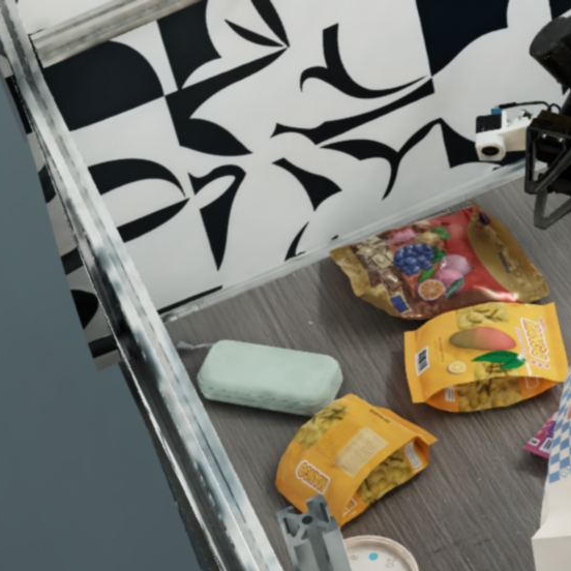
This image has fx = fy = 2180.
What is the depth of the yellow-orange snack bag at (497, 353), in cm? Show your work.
Actual size ~ 18.3 cm
Edges: (406, 375), (562, 339)
Apparent size = sqrt((562 - 406)**2 + (375 - 339)**2) = 160 px
Distance = focal length * actual size / apparent size = 2180 * 18.3 / 160 = 249.3 cm
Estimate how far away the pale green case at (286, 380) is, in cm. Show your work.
Actual size ~ 17.0 cm
Edges: (201, 366), (339, 389)
Apparent size = sqrt((339 - 201)**2 + (389 - 366)**2) = 140 px
Distance = focal length * actual size / apparent size = 2180 * 17.0 / 140 = 264.7 cm
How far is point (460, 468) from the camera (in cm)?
247.8
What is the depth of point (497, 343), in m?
2.512
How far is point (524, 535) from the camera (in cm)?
238.9
